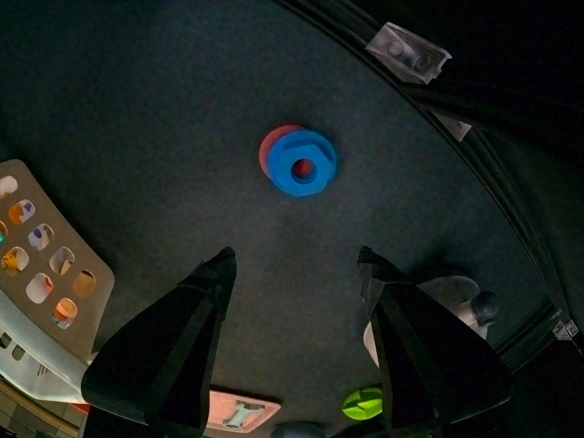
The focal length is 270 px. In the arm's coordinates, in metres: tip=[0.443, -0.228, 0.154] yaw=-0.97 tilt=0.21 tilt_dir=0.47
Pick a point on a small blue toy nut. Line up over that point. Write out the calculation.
Small blue toy nut: pixel (311, 148)
Spot straight below the gripper: (291, 192)
Offset right in the image ≈ 0.007 m
Offset up in the image ≈ 0.039 m
Image right, in the arm's axes = (cos(yaw), sin(yaw)) = (cos(-0.97), sin(-0.97)) = (0.565, -0.825)
Image up, in the arm's axes = (-sin(yaw), cos(yaw)) = (0.825, 0.565)
Move = offset right · image right + offset up · image up = 0.007 · (0.565, -0.825) + 0.039 · (0.825, 0.565) = (0.036, 0.016) m
New position = tip + move = (0.443, -0.228) + (0.036, 0.016) = (0.479, -0.212) m
Distance to move = √(0.036² + 0.016²) = 0.039 m
Lined up to begin with (within 0.02 m)? 0.039 ≥ 0.02, so no
